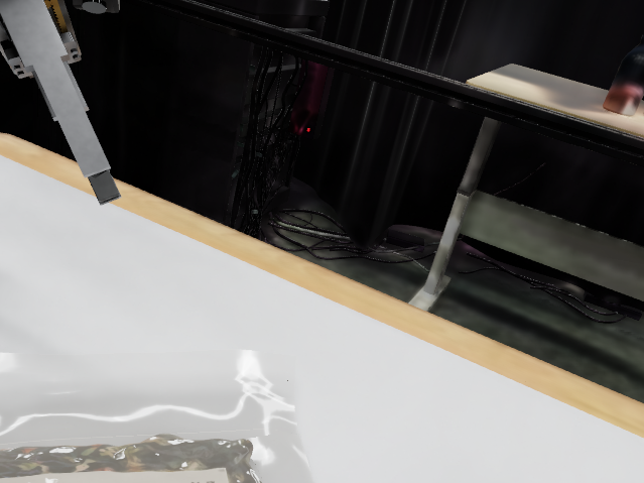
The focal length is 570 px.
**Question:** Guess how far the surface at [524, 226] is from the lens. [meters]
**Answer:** Approx. 1.66m

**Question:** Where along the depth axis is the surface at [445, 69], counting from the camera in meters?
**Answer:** Approx. 1.94m

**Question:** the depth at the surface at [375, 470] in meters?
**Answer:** Approx. 0.31m

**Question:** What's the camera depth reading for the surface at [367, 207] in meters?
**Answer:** Approx. 1.92m

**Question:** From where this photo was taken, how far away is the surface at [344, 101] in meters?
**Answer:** Approx. 2.10m

